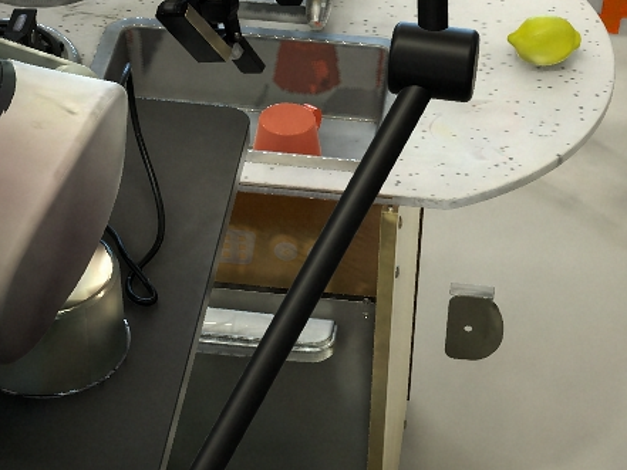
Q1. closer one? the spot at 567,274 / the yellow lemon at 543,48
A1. Closer: the yellow lemon at 543,48

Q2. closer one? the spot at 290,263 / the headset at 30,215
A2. Closer: the headset at 30,215

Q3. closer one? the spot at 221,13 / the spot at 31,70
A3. Closer: the spot at 31,70

